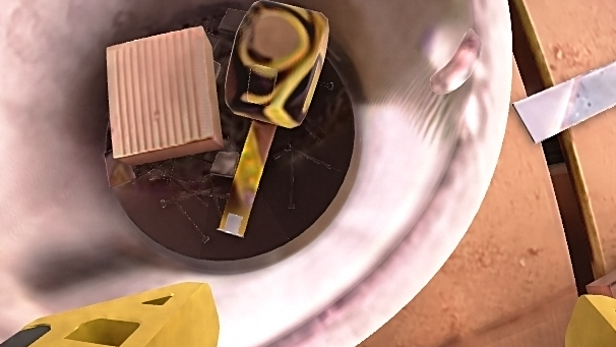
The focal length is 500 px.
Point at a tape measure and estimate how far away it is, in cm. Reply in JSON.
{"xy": [280, 82], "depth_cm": 28.9}
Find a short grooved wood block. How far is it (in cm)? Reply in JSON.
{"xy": [154, 75], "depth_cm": 28.9}
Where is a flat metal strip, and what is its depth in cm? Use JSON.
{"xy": [613, 81], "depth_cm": 40.5}
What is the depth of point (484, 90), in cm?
16.1
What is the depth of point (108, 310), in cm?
7.9
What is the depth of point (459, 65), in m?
0.159
